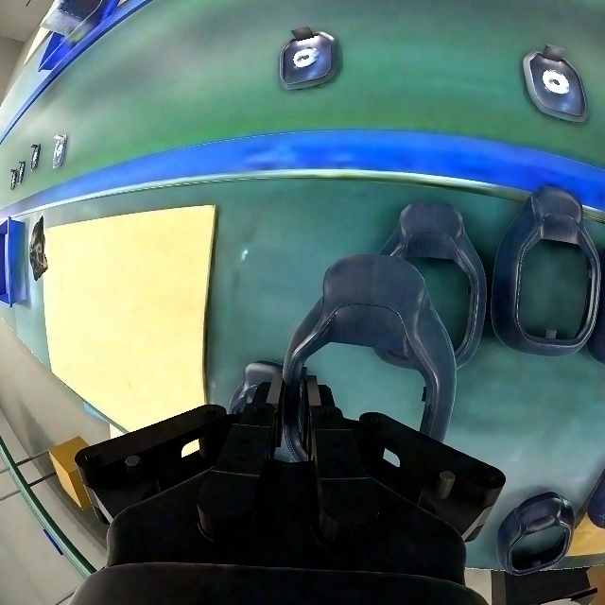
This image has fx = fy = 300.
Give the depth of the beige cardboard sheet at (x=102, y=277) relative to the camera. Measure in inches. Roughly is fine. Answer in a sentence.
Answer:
The depth of the beige cardboard sheet at (x=102, y=277) is 14 inches.
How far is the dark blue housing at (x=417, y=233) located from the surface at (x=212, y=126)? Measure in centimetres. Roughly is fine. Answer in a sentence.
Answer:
A straight line from the dark blue housing at (x=417, y=233) to the surface at (x=212, y=126) would be 25 centimetres long.
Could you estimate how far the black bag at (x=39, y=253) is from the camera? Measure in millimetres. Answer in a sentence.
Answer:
In this image, the depth of the black bag at (x=39, y=253) is roughly 444 millimetres.
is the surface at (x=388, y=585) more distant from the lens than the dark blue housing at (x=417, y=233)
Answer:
no
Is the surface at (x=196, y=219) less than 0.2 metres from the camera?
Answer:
no
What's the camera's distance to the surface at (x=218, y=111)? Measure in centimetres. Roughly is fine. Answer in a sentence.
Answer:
The surface at (x=218, y=111) has a depth from the camera of 28 centimetres.
